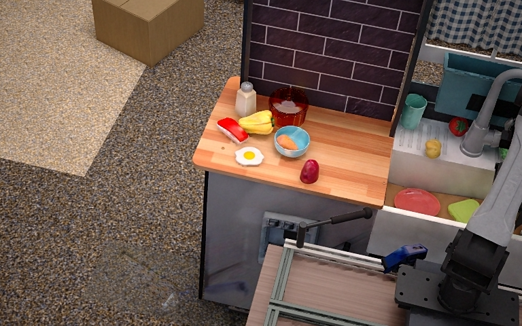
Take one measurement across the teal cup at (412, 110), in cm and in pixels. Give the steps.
True size ≈ 7.7 cm
Edges: (407, 128), (418, 94)
Size in the image = √((418 − 407)² + (128 − 94)²) = 36 px
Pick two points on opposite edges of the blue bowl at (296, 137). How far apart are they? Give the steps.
True size ≈ 7.5 cm
Edges: (274, 141), (309, 141)
Size in the image = 309 − 274 = 35 px
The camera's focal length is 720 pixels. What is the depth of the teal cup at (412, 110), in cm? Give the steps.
Depth = focal length × true size / size in the image = 720 × 7.7 / 36 = 154.0 cm
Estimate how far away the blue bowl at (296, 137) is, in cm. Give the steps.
Depth = focal length × true size / size in the image = 720 × 7.5 / 35 = 154.3 cm
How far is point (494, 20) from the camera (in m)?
1.346
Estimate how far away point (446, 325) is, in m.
1.155
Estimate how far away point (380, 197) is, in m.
1.407
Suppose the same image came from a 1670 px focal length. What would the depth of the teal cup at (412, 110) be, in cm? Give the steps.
Depth = focal length × true size / size in the image = 1670 × 7.7 / 36 = 357.2 cm
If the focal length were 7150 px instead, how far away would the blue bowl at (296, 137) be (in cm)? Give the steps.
Depth = focal length × true size / size in the image = 7150 × 7.5 / 35 = 1532.1 cm
